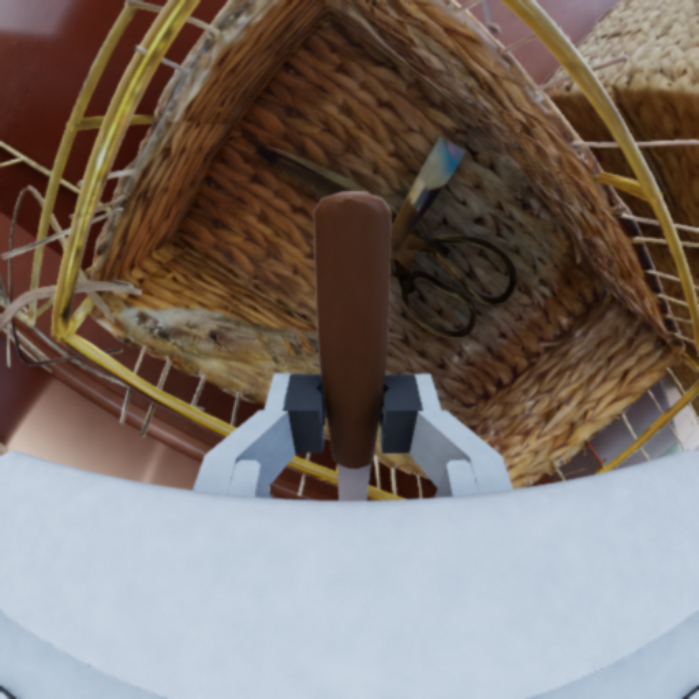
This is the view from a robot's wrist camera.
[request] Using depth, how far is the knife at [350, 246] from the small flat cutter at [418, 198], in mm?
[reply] 208
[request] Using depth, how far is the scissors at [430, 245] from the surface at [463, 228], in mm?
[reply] 40
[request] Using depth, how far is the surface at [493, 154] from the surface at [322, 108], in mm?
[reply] 144
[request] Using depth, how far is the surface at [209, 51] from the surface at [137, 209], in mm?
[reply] 98
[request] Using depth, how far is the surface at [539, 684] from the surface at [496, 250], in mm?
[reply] 290
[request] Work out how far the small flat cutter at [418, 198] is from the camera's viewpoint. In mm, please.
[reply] 244
